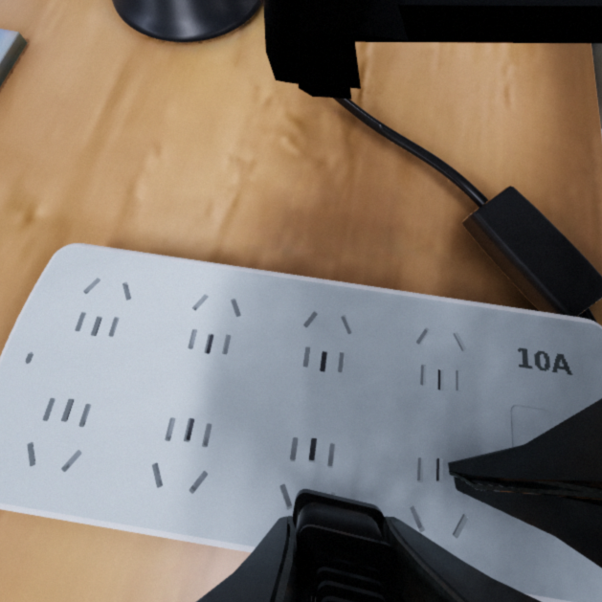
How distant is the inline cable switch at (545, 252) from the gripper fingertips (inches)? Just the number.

5.6

